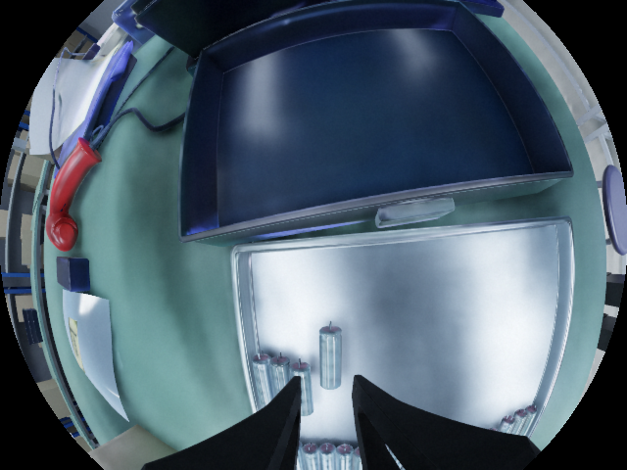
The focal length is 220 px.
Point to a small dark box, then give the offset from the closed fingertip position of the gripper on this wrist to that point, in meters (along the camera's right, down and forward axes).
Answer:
[72,276], offset (-0.377, -0.003, 0.100)

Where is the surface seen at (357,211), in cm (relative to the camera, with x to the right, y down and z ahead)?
(2.1, -1.1, 10.1)

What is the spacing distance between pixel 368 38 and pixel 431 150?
128 millimetres

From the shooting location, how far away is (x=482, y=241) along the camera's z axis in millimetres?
109

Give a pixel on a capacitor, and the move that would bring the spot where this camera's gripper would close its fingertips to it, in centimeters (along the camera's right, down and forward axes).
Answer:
[330,372], offset (0.4, 1.4, 3.0)

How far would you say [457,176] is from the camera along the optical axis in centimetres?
11.5

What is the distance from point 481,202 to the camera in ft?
0.37

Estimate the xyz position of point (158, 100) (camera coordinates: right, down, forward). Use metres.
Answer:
(-0.209, -0.181, 0.199)

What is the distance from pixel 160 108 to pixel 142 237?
166 mm

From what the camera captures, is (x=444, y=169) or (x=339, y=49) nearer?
(x=444, y=169)

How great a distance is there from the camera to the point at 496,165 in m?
0.11

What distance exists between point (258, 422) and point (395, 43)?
25.1cm

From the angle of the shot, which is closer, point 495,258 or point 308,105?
point 495,258

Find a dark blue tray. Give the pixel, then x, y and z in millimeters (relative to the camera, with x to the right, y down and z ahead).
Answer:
(311, 129), at (-2, -73, 139)

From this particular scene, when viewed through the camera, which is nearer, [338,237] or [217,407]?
[338,237]

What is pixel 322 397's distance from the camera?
0.405 feet

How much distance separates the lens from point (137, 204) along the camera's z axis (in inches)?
7.22

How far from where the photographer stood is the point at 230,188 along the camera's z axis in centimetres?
14.9

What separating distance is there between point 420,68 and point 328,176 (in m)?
0.13

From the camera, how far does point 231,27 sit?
0.14 meters
